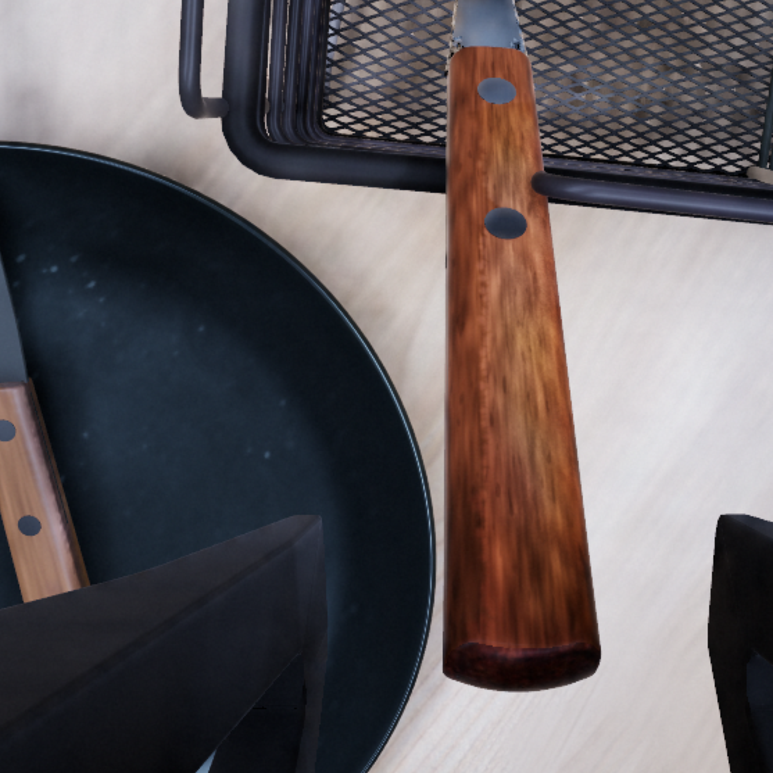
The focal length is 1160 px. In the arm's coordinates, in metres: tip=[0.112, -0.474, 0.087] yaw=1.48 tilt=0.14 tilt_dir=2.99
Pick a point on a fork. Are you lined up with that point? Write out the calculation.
Fork: at (540, 609)
Going straight down, the gripper lands at: (510, 508)
Gap right in the image ≈ 0.003 m
Gap up in the image ≈ -0.008 m
Image right, in the arm's axes = (cos(yaw), sin(yaw)) = (cos(1.48), sin(1.48)) = (0.091, 0.996)
Image up, in the arm's axes = (-sin(yaw), cos(yaw)) = (-0.996, 0.091)
Move = gap right × image right + gap up × image up = 0.003 × (0.091, 0.996) + (-0.008) × (-0.996, 0.091) = (0.008, 0.002) m
Goal = tip + move = (0.112, -0.474) + (0.008, 0.002) = (0.120, -0.472) m
Length of the move = √(0.008² + 0.002²) = 0.008 m
Lined up (within 0.02 m)? 0.008 < 0.02, so yes
